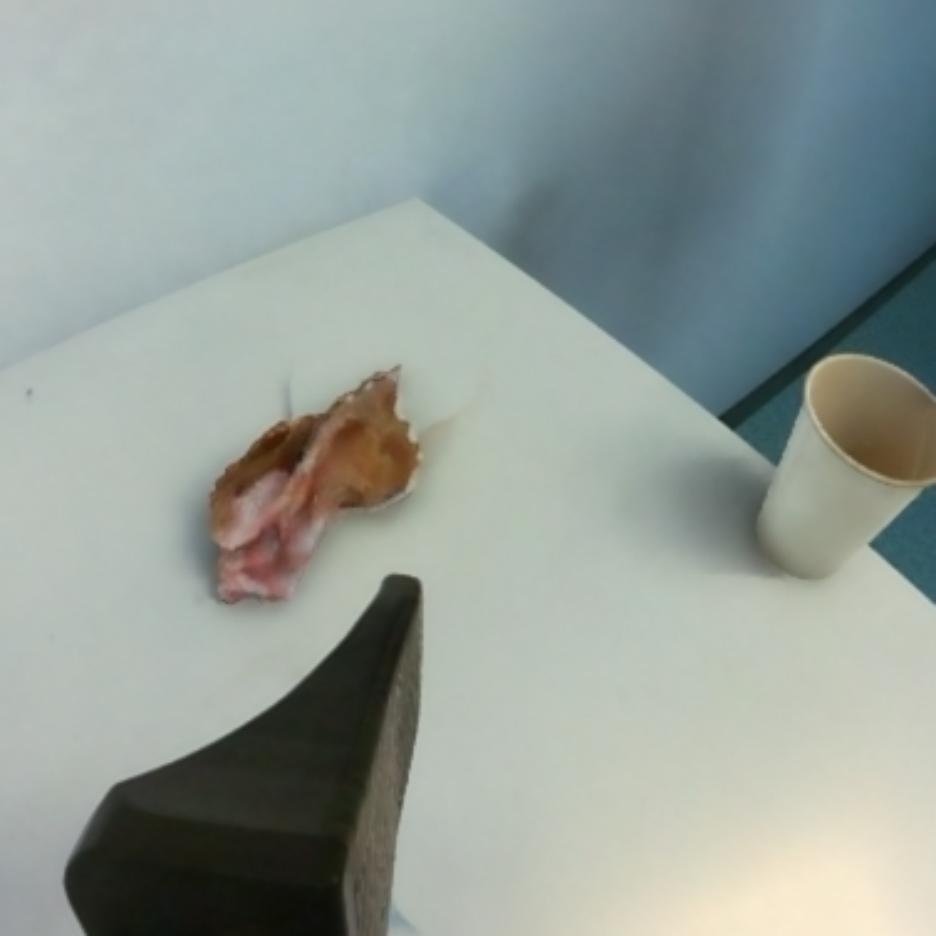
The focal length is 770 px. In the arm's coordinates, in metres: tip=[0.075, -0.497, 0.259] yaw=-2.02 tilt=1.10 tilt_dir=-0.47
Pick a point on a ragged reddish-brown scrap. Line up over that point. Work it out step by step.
Ragged reddish-brown scrap: pixel (375, 451)
Where the gripper would land: (546, 842)
Error right in the picture: about -0.076 m
Error up in the picture: about 0.163 m
Picture right, in the arm's axes = (cos(yaw), sin(yaw)) = (cos(-2.02), sin(-2.02)) = (-0.434, -0.901)
Picture up, in the arm's axes = (-sin(yaw), cos(yaw)) = (0.901, -0.434)
Move = error right * picture right + error up * picture up = -0.076 * (-0.434, -0.901) + 0.163 * (0.901, -0.434) = (0.180, -0.002) m
Target = tip + move = (0.075, -0.497) + (0.180, -0.002) = (0.255, -0.499) m
Distance to move = sqrt(0.180^2 + (-0.002)^2) = 0.180 m
Lined up already (within 0.02 m)? 0.180 >= 0.02, so no
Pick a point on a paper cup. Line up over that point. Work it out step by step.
Paper cup: pixel (850, 481)
Where the gripper would land: (546, 842)
Error right in the picture: about 0.111 m
Error up in the picture: about 0.115 m
Picture right, in the arm's axes = (cos(yaw), sin(yaw)) = (cos(-2.02), sin(-2.02)) = (-0.434, -0.901)
Picture up, in the arm's axes = (-sin(yaw), cos(yaw)) = (0.901, -0.434)
Move = error right * picture right + error up * picture up = 0.111 * (-0.434, -0.901) + 0.115 * (0.901, -0.434) = (0.055, -0.150) m
Target = tip + move = (0.075, -0.497) + (0.055, -0.150) = (0.130, -0.647) m
Distance to move = sqrt(0.055^2 + (-0.150)^2) = 0.160 m
Lined up already (within 0.02 m)? 0.160 >= 0.02, so no
